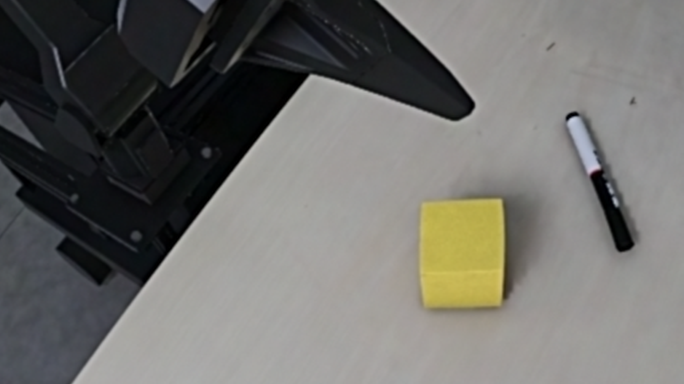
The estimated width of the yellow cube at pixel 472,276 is 6 centimeters.
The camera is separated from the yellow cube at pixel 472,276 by 45 centimeters.
